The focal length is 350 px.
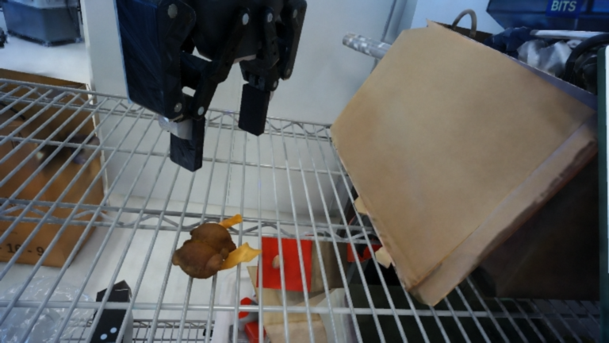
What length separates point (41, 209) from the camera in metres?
0.959

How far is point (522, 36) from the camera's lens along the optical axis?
437mm

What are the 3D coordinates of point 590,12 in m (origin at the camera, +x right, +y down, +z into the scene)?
(0.332, -0.185, 0.401)

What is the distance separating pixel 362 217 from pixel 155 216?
0.620 meters

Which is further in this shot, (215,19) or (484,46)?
(484,46)

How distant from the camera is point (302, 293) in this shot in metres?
0.626

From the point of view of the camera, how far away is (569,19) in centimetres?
42.9

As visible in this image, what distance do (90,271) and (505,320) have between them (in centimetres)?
92.8

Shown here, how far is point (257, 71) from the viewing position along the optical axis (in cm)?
25.2

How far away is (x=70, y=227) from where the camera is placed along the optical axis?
1.070 meters

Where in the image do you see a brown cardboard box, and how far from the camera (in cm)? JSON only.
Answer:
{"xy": [484, 132], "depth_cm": 32.8}

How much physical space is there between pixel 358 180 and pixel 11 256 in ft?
3.758

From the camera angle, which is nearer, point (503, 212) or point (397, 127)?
point (503, 212)

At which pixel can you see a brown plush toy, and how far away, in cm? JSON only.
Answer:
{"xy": [212, 253], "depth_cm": 29.0}

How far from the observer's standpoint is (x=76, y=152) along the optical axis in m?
0.414

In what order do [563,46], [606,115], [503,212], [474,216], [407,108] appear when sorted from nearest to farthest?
1. [606,115]
2. [503,212]
3. [474,216]
4. [563,46]
5. [407,108]

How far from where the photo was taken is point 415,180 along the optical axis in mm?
375

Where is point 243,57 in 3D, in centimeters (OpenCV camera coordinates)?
(-3.9, -7.2, 21.8)

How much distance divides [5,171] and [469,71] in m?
1.091
